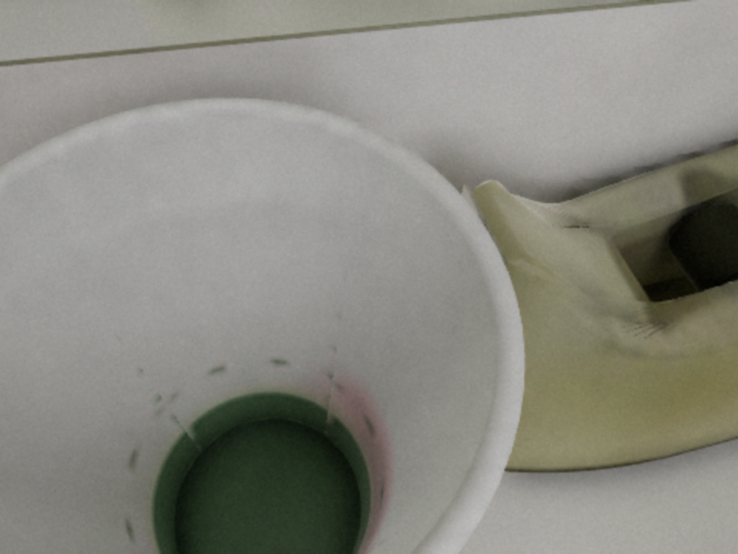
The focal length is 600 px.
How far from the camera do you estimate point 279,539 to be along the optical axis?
0.506 feet

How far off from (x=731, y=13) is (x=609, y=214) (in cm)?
5.5

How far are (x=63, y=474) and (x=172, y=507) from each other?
55mm

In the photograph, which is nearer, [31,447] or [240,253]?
[31,447]

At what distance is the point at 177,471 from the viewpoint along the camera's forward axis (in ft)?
0.517

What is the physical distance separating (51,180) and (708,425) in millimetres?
173

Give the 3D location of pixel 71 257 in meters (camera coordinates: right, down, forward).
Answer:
(-0.053, -0.003, 0.103)

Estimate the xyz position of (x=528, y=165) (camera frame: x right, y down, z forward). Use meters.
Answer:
(0.046, -0.032, 0.174)

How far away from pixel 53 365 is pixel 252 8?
0.284 ft

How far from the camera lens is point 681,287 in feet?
0.663

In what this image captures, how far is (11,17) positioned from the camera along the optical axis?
0.127 m

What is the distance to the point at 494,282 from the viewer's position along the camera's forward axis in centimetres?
8.0

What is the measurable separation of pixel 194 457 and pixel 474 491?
4.73 inches

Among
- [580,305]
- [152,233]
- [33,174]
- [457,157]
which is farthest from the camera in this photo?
[457,157]

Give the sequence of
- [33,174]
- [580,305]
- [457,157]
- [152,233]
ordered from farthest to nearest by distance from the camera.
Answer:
1. [457,157]
2. [580,305]
3. [152,233]
4. [33,174]

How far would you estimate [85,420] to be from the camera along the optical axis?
0.117m

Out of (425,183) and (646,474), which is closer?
(425,183)

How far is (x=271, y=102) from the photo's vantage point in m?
0.099

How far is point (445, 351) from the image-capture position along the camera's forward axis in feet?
0.316

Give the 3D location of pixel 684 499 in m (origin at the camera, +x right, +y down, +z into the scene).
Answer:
(0.088, 0.062, 0.173)

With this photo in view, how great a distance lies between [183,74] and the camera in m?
0.129

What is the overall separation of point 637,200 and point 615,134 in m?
0.020
